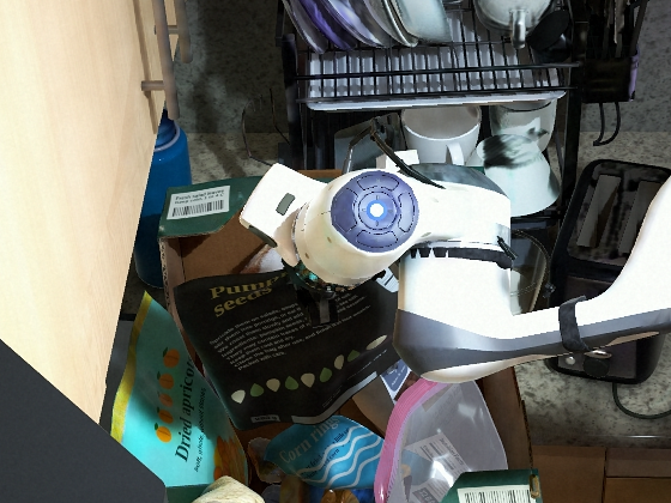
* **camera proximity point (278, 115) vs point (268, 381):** point (268, 381)
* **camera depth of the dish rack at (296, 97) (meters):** 2.26
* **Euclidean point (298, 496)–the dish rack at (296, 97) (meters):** 0.55
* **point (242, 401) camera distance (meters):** 1.86
